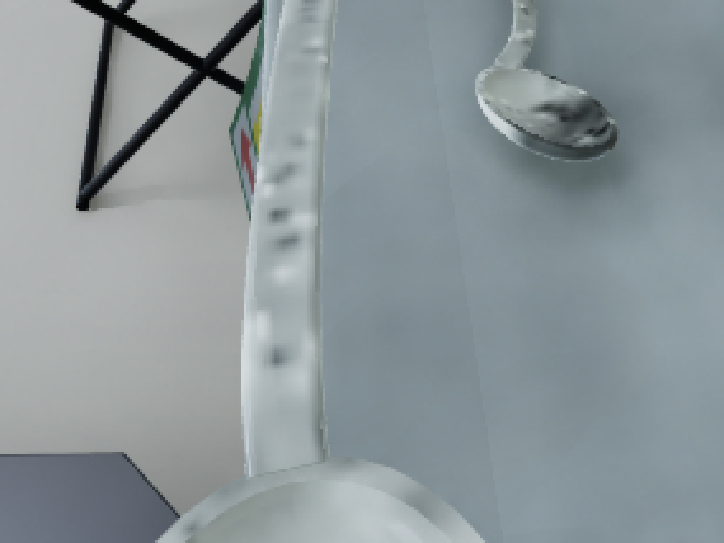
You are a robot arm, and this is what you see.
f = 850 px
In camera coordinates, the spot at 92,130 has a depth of 133.9cm.
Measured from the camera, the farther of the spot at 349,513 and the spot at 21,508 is the spot at 21,508.
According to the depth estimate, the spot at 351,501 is 6.3cm from the camera.
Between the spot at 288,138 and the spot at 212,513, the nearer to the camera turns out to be the spot at 212,513.
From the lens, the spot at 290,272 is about 7.2cm away.
